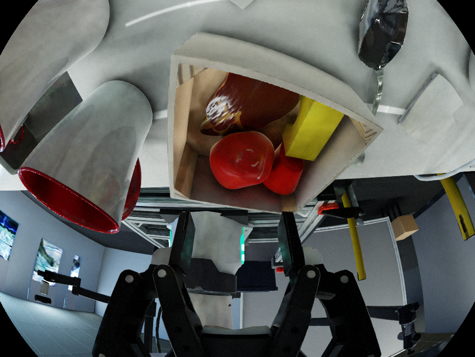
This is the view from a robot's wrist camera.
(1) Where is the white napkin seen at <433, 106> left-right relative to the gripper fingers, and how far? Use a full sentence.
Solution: The left/right displacement of the white napkin seen at <433, 106> relative to the tool tip is 22.4 cm to the right.
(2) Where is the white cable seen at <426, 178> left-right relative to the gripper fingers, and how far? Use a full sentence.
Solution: The left/right displacement of the white cable seen at <426, 178> relative to the tool tip is 36.0 cm to the right.
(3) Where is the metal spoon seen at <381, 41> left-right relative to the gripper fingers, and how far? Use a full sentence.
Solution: The left/right displacement of the metal spoon seen at <381, 41> relative to the tool tip is 11.7 cm to the right.
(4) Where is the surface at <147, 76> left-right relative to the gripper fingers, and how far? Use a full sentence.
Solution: The left/right displacement of the surface at <147, 76> relative to the tool tip is 7.6 cm to the left.
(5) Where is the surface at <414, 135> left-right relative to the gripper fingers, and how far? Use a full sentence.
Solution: The left/right displacement of the surface at <414, 135> relative to the tool tip is 22.8 cm to the right.
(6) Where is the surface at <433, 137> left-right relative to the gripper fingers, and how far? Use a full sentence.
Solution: The left/right displacement of the surface at <433, 137> relative to the tool tip is 28.2 cm to the right.
